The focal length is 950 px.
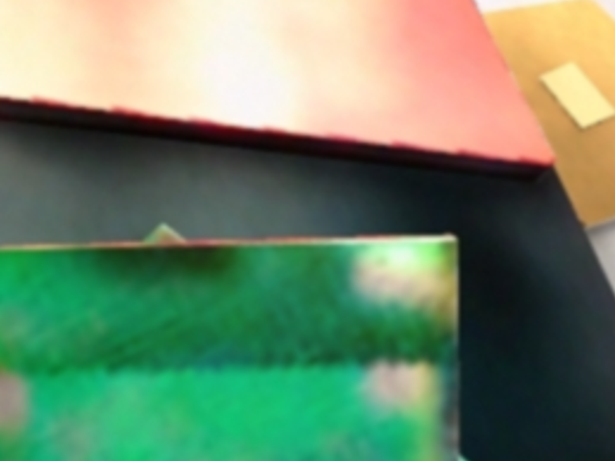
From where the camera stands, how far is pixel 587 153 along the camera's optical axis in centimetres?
94.9

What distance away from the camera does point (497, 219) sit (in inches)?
14.51

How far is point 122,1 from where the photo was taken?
34.4 cm

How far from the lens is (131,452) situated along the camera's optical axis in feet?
0.257

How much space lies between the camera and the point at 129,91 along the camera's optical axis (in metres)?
0.316

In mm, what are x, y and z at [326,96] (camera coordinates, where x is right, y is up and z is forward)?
(7, 50, 356)

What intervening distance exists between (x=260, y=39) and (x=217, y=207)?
0.266 ft

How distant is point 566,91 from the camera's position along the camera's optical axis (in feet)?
3.267

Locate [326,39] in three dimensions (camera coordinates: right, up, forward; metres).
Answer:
(0.007, 0.076, 0.379)

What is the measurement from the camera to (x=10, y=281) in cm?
7.4

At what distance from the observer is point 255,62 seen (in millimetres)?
352

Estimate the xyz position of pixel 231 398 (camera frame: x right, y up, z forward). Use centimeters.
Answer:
(-0.6, -1.3, 7.9)

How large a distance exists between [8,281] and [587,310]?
30.8 centimetres

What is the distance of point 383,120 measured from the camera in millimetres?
361
